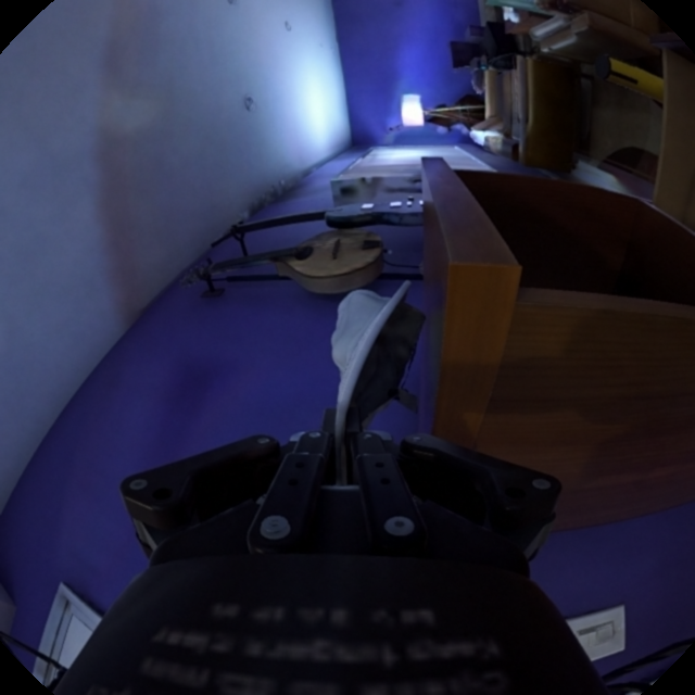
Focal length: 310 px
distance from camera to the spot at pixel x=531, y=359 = 14.7 cm
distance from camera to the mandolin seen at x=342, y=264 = 81.6 cm
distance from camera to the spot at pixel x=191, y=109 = 109.4 cm
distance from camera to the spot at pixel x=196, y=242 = 133.9 cm
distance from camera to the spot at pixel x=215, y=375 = 72.7 cm
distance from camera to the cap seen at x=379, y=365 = 35.8 cm
